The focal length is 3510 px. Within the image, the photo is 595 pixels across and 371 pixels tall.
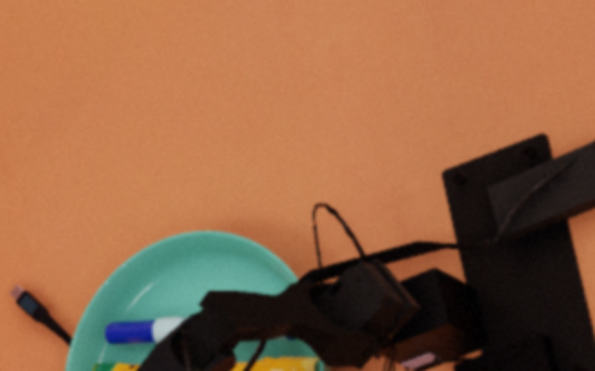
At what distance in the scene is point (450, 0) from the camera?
217.2 centimetres

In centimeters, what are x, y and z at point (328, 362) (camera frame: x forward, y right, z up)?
(203.5, 1.8, -10.3)

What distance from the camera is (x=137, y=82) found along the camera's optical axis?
2273 millimetres

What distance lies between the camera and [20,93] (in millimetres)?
2316

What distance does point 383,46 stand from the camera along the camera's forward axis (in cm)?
218.8

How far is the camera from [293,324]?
2.00 metres

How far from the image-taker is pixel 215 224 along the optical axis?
2219mm

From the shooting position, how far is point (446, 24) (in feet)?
7.12

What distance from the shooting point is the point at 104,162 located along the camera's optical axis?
227.1 centimetres

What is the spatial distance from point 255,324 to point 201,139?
291mm

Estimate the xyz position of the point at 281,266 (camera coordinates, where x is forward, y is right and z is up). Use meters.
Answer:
(2.136, -0.010, -0.049)

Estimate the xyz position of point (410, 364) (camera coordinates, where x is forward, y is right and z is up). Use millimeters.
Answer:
(2105, 68, -107)

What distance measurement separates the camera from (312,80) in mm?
2208
